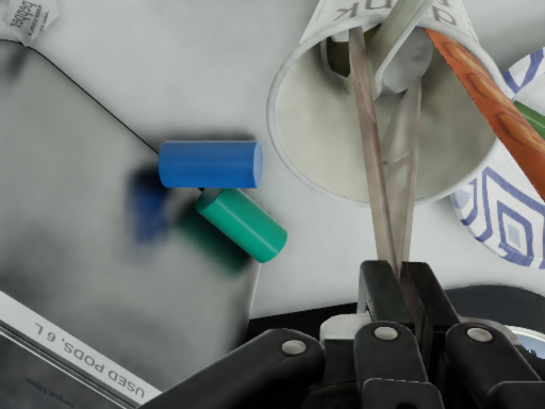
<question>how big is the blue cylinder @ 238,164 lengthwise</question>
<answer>7 cm.</answer>
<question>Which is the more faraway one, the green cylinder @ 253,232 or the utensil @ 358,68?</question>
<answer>The green cylinder.</answer>
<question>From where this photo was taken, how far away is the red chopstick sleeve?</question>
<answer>14 cm.</answer>
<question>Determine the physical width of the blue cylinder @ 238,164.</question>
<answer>3 cm.</answer>
